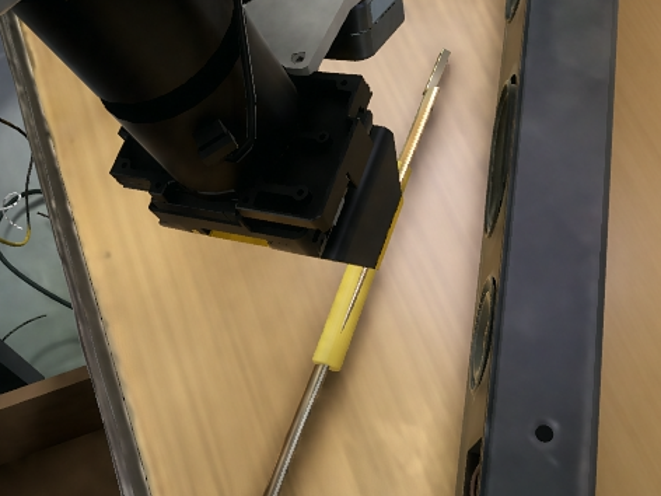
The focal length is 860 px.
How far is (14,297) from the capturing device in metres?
1.351

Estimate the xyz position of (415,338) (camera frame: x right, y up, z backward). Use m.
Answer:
(0.045, -0.048, -0.455)

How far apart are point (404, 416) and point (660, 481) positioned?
0.417 feet

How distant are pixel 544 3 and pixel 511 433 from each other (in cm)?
22.9

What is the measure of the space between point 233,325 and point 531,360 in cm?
16.2

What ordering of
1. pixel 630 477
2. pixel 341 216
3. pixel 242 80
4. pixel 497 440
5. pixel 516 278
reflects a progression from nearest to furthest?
pixel 242 80 → pixel 341 216 → pixel 497 440 → pixel 516 278 → pixel 630 477

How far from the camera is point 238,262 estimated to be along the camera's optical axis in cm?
47.5

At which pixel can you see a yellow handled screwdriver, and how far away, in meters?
(334, 342), 0.442 meters

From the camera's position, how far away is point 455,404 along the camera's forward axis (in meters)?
0.440

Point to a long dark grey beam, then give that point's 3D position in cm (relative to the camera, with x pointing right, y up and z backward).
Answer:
(538, 285), at (9.4, -1.7, -39.3)

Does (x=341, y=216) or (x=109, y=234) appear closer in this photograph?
(x=341, y=216)

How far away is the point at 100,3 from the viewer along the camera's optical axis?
230 millimetres

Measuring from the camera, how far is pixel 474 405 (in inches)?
16.06

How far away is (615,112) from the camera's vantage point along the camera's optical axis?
511 mm

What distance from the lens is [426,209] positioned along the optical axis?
0.487 metres

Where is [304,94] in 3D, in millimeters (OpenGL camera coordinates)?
(-10, 57, -322)

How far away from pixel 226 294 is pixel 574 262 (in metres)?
0.183

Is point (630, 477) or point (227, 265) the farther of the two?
point (227, 265)

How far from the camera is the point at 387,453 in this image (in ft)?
1.411
